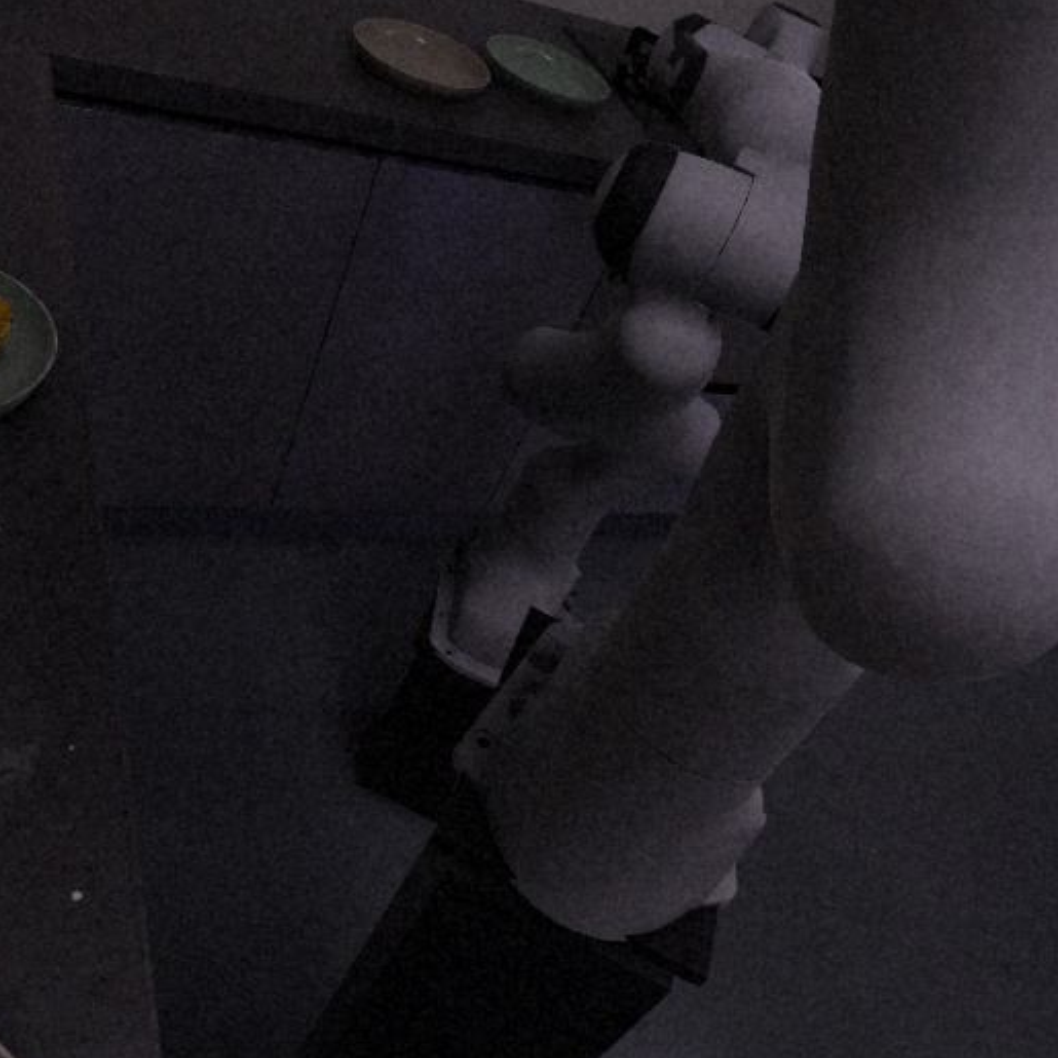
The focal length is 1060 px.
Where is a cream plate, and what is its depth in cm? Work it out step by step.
Location: (459, 70)
Opposite edges: (353, 33), (486, 86)
Apparent size = sqrt((486 - 353)^2 + (86 - 33)^2) = 143 px
Real size: about 20.1 cm
Distance from the camera = focal length * real size / apparent size = 1060 * 20.1 / 143 = 149.0 cm
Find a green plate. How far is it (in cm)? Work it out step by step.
Location: (568, 81)
Opposite edges: (487, 44), (601, 102)
Apparent size = sqrt((601 - 487)^2 + (102 - 44)^2) = 128 px
Real size: about 19.8 cm
Distance from the camera = focal length * real size / apparent size = 1060 * 19.8 / 128 = 164.0 cm
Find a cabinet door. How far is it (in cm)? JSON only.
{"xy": [514, 247], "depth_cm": 153.6}
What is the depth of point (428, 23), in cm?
163.8
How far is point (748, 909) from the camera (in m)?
1.654
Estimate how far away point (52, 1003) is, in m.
0.480
